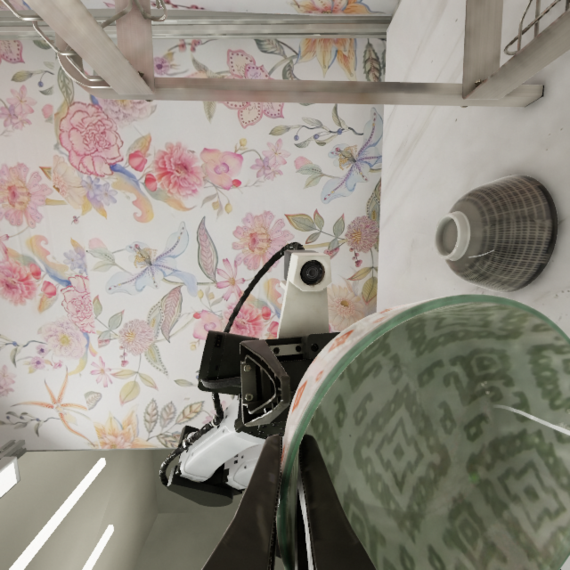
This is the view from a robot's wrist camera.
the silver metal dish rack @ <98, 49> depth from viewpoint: 186 mm.
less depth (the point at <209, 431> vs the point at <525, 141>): The point at <525, 141>.
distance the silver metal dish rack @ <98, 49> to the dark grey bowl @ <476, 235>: 322 mm.
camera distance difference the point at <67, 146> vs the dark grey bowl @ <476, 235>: 421 mm.
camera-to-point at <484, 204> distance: 260 mm.
